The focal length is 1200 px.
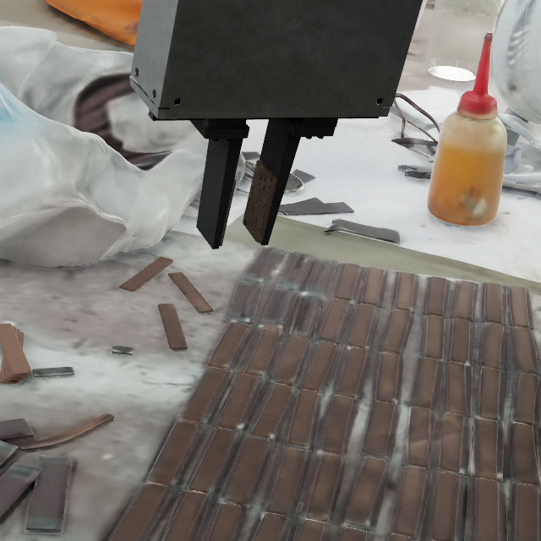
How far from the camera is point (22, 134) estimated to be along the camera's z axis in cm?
83.0

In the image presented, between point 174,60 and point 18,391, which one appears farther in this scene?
point 18,391

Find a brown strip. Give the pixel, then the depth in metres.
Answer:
[173, 328], 0.827 metres

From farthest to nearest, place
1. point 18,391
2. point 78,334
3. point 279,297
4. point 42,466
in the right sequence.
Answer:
point 279,297, point 78,334, point 18,391, point 42,466

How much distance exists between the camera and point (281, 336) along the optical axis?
2.741 feet

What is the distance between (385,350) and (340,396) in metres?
0.078

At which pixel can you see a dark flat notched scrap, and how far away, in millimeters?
(313, 204), 1079 millimeters

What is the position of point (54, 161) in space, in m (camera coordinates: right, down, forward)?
(-0.151, -0.077, 0.838)

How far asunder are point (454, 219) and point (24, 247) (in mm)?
396

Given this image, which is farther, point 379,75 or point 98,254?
point 98,254

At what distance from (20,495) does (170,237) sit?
36.5cm

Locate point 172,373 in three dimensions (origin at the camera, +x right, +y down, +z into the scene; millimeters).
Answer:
(-64, 67, 777)

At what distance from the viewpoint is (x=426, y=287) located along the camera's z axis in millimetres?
934

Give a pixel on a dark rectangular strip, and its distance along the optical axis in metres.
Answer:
(40,518), 0.625 metres

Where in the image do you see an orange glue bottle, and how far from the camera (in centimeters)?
(466, 183), 105.6 centimeters

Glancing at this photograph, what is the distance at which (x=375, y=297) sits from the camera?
90.6 centimetres

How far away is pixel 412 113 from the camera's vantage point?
133.3 cm

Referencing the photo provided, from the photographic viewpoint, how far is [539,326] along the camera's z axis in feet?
2.931

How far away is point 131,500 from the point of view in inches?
25.65

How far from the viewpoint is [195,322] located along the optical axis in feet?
2.765

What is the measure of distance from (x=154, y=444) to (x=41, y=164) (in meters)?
0.237
